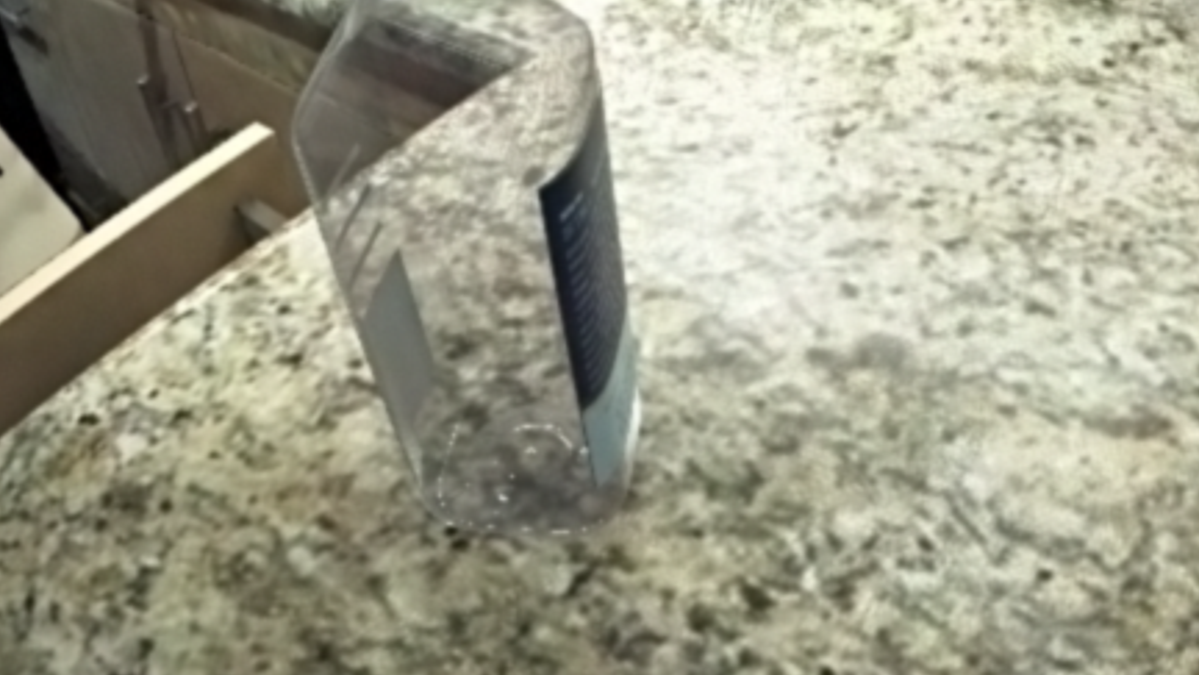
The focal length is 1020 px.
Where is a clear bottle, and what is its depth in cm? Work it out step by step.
Pixel: (525, 437)
Edges: (330, 261), (618, 225)
Size in pixels = sqrt((618 - 330)^2 + (261 - 225)^2) = 290 px
Real size ≈ 6.7 cm
Depth = focal length * real size / size in pixels = 1020 * 6.7 / 290 = 23.6 cm
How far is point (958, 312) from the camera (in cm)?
33.5
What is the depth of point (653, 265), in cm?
35.6
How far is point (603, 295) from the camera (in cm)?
23.3
